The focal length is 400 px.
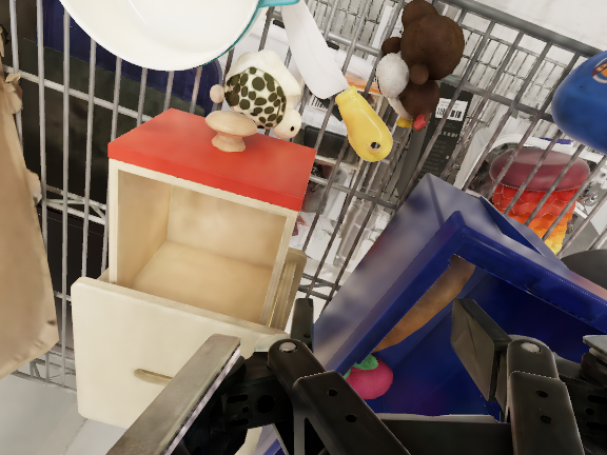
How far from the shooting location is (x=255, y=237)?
13.61 inches

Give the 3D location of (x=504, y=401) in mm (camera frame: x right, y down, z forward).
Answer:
(61, 53, 122)

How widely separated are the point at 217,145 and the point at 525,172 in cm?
59.2

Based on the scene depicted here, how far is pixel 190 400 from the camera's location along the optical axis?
0.291 ft

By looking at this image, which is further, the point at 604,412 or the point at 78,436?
the point at 78,436

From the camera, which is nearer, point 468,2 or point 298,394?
point 298,394

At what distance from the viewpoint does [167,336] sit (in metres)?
0.275

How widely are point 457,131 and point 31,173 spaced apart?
2.214ft

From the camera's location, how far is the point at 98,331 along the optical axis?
0.281 meters

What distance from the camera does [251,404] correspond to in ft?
0.371

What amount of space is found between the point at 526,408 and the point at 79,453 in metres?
1.126

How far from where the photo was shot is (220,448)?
0.365 feet

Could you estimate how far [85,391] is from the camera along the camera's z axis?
31.7 centimetres

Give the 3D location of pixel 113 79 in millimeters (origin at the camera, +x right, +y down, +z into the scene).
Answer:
(-316, -246, 662)

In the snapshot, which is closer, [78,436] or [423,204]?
[423,204]

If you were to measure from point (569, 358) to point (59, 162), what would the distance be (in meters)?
0.830

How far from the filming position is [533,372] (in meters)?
0.104

